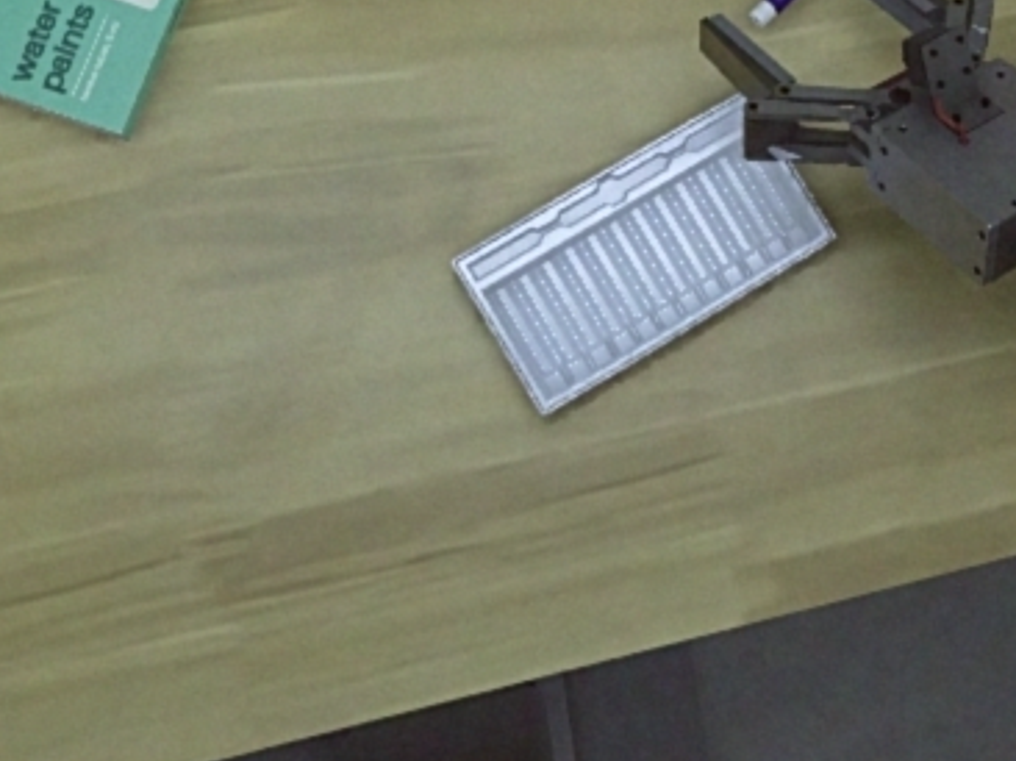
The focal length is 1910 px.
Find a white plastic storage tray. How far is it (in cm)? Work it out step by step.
Pixel: (659, 231)
Edges: (599, 175), (689, 327)
Apparent size = √((689 - 599)² + (327 - 175)²) = 177 px
Actual size ≈ 9.3 cm
Depth = focal length · actual size / apparent size = 1910 · 9.3 / 177 = 100.4 cm
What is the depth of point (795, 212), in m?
1.033
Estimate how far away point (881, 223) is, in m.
1.043
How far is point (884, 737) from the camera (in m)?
1.705
